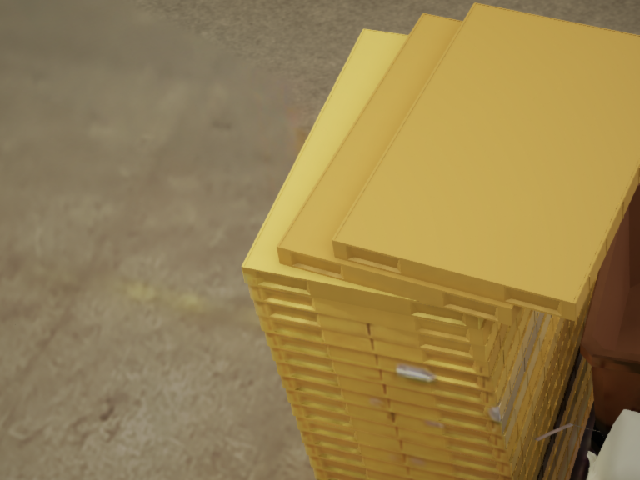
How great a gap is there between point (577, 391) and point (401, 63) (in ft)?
2.605

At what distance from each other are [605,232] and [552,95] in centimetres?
31.8

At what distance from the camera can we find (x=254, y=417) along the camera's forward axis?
141.12 inches

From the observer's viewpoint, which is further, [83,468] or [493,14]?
[83,468]

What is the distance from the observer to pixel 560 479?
3289mm

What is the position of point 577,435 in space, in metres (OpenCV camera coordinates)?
(0.518, 0.392, 3.402)

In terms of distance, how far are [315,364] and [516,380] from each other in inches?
13.20

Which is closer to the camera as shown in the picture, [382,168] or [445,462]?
[382,168]

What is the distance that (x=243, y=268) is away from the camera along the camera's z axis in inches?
105.52

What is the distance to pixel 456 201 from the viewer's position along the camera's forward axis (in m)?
2.616

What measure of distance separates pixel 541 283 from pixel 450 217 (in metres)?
0.195

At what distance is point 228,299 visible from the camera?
3.824 meters

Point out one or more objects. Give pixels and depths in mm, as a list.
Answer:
- folded yellow crate (492, 150): 2685 mm

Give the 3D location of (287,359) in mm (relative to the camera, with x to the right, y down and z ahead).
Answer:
(-55, 200, 2839)

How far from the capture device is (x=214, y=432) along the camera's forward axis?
11.703ft

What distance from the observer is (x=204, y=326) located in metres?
3.777

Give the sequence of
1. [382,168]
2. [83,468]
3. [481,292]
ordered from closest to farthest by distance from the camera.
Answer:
[481,292] < [382,168] < [83,468]

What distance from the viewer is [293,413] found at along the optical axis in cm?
296.3
